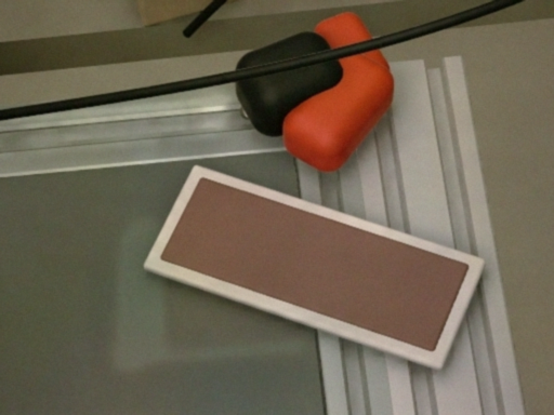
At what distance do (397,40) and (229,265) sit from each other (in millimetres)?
140

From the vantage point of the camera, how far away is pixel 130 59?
1104 mm

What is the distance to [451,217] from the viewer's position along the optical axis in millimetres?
973

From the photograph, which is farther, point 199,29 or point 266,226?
point 199,29

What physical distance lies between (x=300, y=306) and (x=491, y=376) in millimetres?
94

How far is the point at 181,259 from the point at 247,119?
8.9 cm

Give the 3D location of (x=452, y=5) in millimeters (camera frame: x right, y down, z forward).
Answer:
(95, -109, 1092)

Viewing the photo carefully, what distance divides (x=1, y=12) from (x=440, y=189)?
27.0 centimetres

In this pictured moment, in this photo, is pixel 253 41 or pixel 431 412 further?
pixel 253 41

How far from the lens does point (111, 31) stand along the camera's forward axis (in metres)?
1.081

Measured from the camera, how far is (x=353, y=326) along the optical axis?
932 millimetres

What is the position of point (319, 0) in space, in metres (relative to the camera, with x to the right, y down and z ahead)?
(0.023, -0.111, 1.086)

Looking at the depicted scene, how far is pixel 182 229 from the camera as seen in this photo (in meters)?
0.962

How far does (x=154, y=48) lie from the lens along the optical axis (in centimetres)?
109.7

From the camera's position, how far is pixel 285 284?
94.4cm

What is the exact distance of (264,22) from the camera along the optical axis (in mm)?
1087

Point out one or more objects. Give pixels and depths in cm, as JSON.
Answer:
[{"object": "brown rectangular slab", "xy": [409, 282], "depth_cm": 94.2}]
